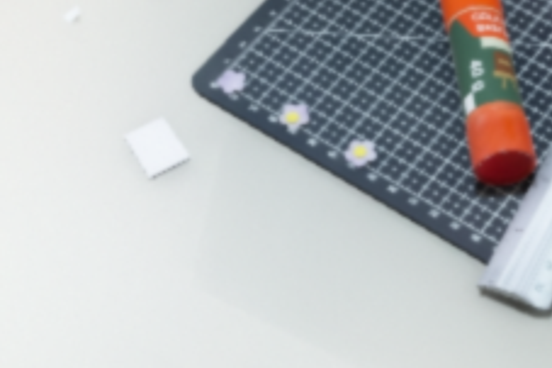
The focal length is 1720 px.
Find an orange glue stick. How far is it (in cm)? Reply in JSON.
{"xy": [504, 157], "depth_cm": 65.8}
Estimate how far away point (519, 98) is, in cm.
67.0
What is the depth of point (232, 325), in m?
0.650
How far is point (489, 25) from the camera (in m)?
0.684
